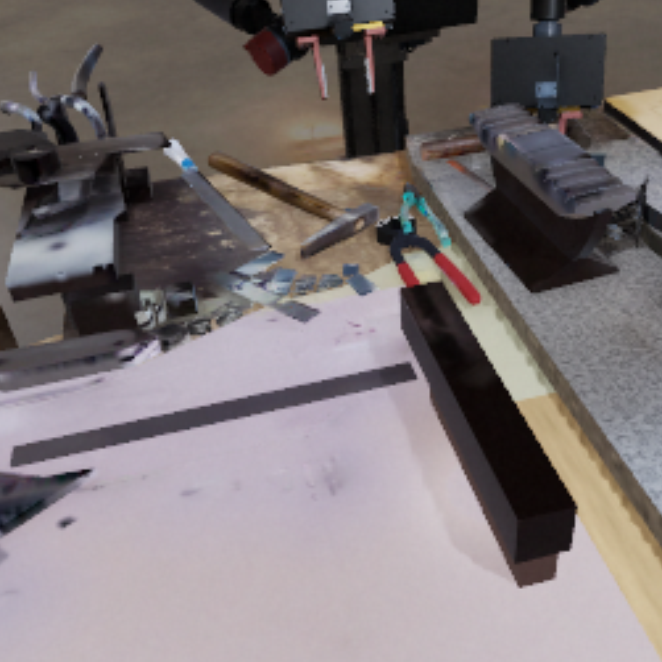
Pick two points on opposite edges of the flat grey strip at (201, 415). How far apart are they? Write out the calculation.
Real span ~ 40.8 cm
Endpoints: (10, 457), (413, 370)
Span in the image = sqrt((413 - 10)**2 + (457 - 370)**2) = 412 px
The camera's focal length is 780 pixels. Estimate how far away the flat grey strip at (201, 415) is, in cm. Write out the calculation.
Depth = focal length * real span / span in the image = 780 * 40.8 / 412 = 77.2 cm
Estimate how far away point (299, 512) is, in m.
0.678
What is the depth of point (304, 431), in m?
0.757
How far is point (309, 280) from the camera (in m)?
0.965
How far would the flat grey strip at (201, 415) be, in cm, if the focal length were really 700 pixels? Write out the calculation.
Depth = focal length * real span / span in the image = 700 * 40.8 / 412 = 69.3 cm
